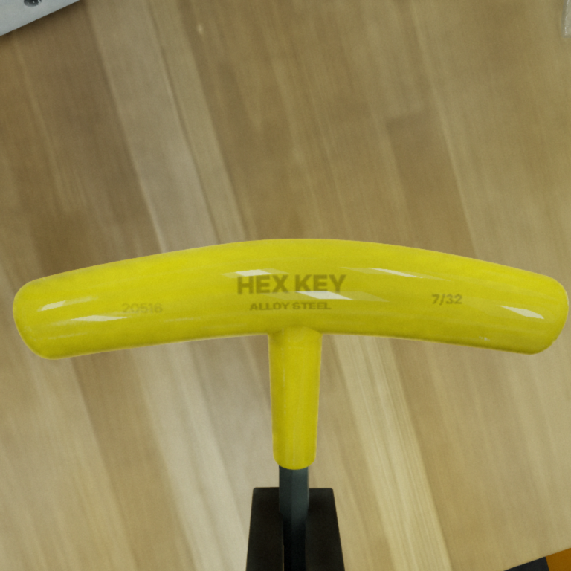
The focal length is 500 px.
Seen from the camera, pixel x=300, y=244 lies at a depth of 0.09 m.
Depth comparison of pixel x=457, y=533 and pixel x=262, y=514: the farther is pixel x=457, y=533.
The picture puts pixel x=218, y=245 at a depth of 0.09 m.
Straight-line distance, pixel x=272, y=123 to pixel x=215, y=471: 0.17 m.
